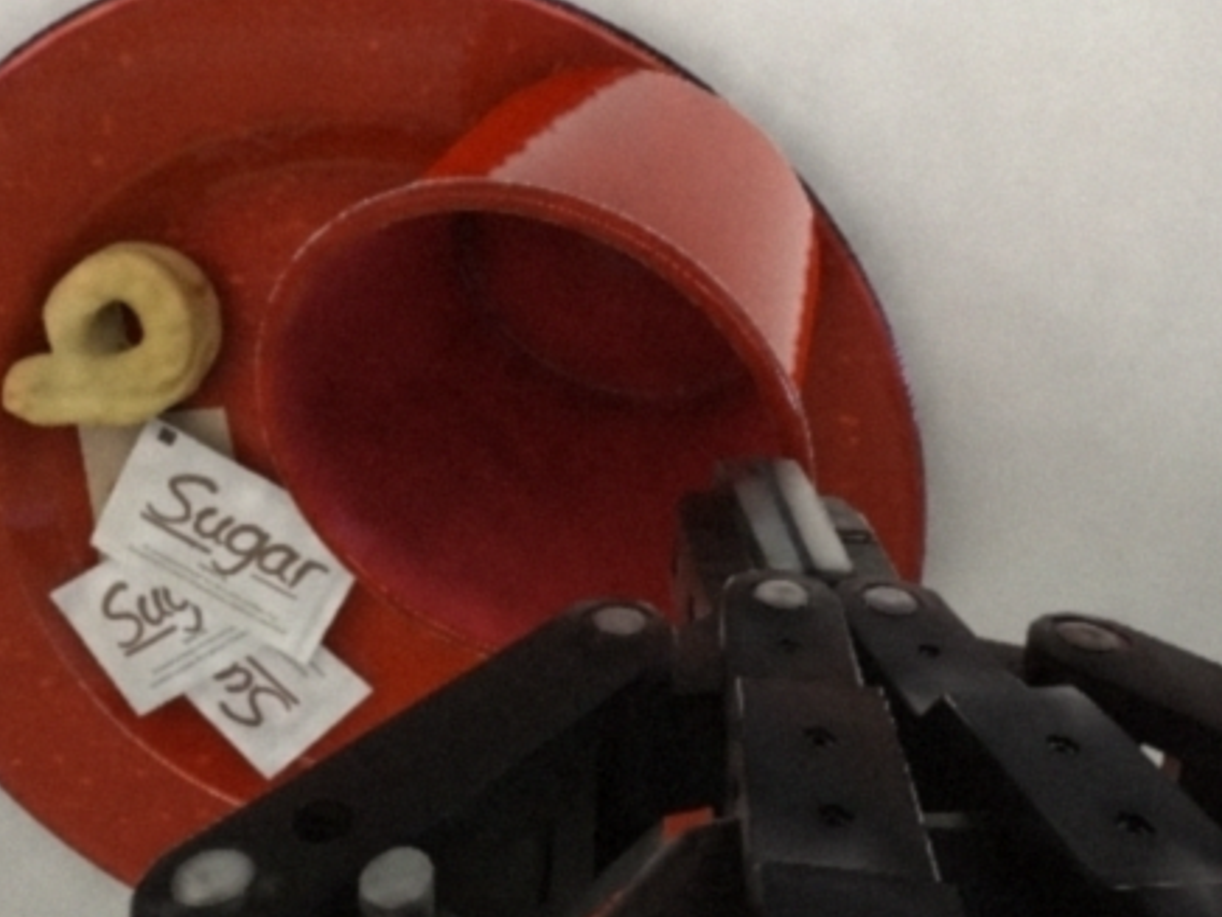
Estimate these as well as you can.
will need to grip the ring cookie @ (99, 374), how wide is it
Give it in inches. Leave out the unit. 1.6
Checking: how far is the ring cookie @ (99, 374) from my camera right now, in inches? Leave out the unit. 10.8
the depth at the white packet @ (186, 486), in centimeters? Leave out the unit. 28.1
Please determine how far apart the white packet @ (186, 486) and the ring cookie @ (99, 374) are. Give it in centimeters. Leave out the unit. 3.4
